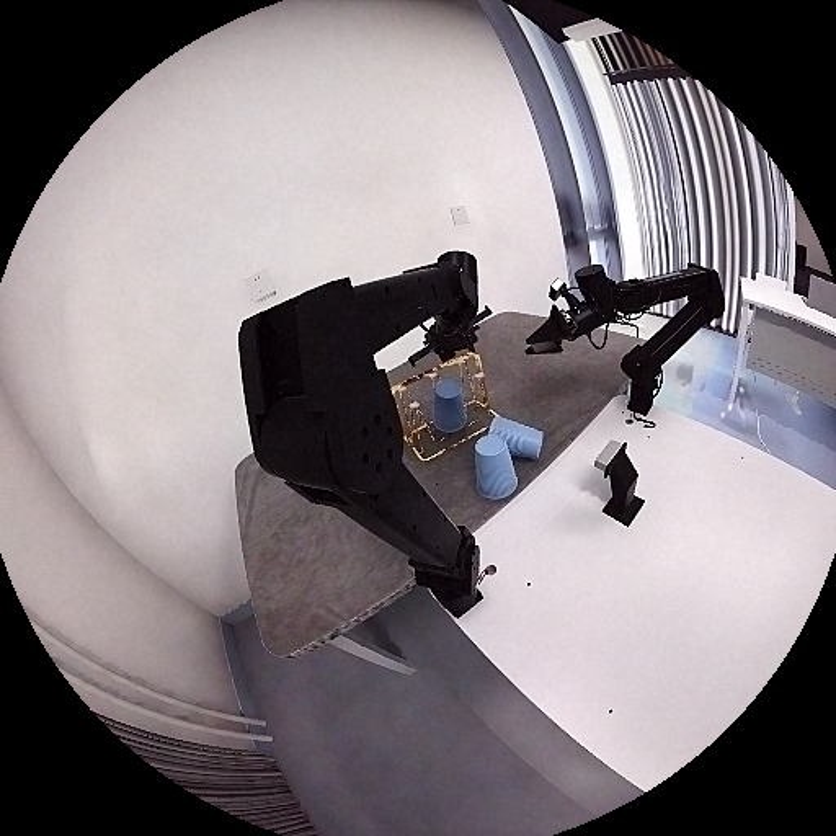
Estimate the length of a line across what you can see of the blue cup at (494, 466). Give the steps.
Actual size ~ 6.6 cm
Edges: (476, 468), (512, 465)
Apparent size = sqrt((512 - 476)**2 + (468 - 465)**2) = 36 px
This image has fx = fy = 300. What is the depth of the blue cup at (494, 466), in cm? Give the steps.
Distance from the camera = focal length * actual size / apparent size = 300 * 6.6 / 36 = 55.0 cm
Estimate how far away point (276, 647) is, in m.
0.393
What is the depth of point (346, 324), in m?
0.142
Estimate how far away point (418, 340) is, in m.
1.231
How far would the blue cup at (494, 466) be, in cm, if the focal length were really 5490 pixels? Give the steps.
Distance from the camera = focal length * actual size / apparent size = 5490 * 6.6 / 36 = 1006.5 cm
